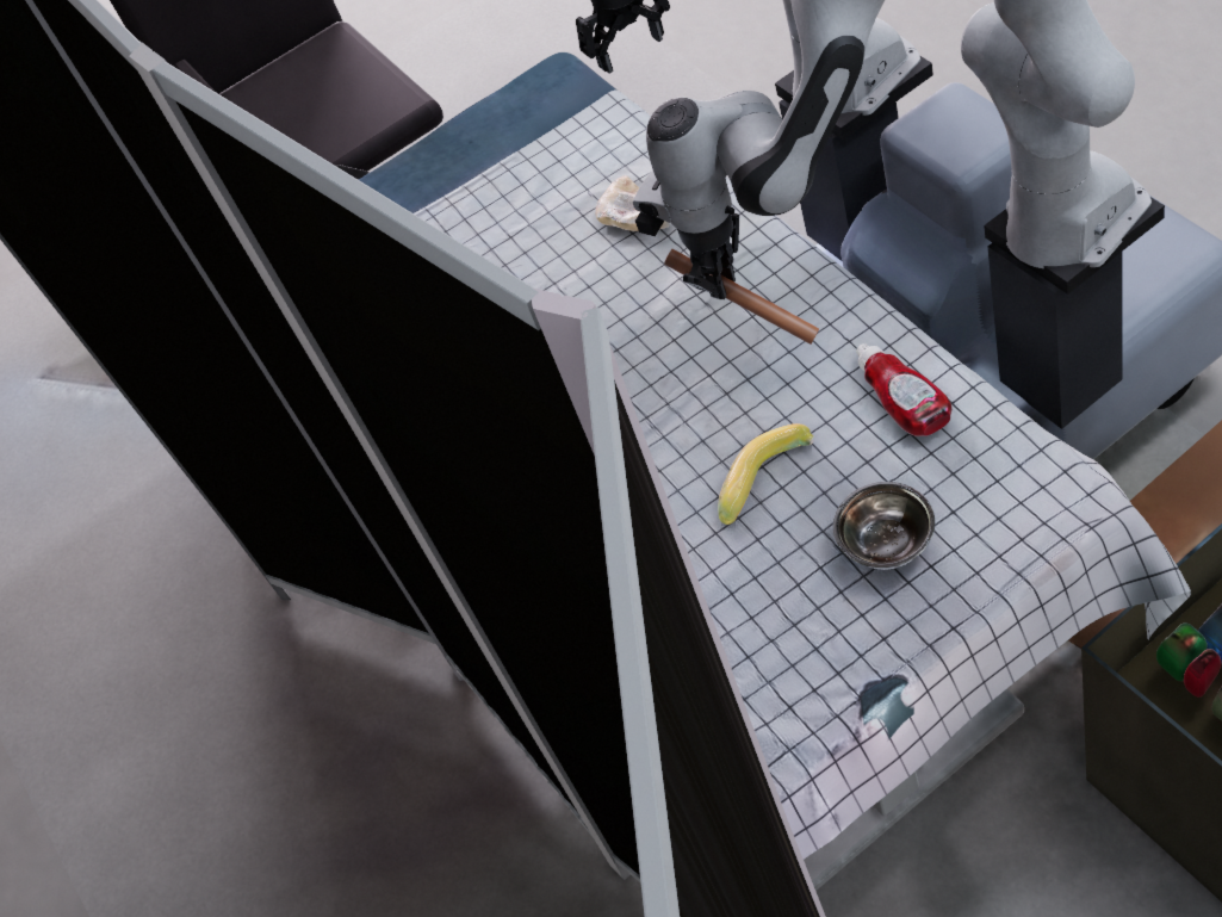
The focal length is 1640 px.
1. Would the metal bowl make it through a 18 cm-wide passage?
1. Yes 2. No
1
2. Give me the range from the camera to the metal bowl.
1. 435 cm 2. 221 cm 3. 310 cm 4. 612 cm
2
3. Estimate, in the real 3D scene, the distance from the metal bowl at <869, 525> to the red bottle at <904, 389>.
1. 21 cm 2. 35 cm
1
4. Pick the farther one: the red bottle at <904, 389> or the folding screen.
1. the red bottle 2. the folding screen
1
